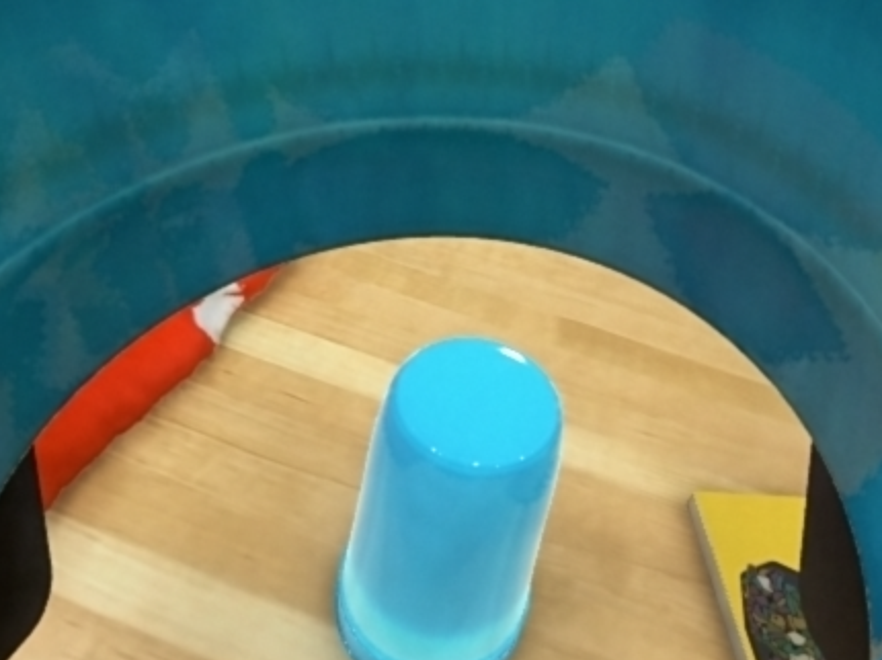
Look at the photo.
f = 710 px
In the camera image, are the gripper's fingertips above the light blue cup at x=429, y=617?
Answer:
yes
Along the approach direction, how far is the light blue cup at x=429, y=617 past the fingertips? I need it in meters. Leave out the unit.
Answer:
0.130
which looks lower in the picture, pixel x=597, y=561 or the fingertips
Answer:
pixel x=597, y=561
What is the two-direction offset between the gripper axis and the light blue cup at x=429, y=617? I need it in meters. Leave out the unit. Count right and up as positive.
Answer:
[-0.012, -0.122]
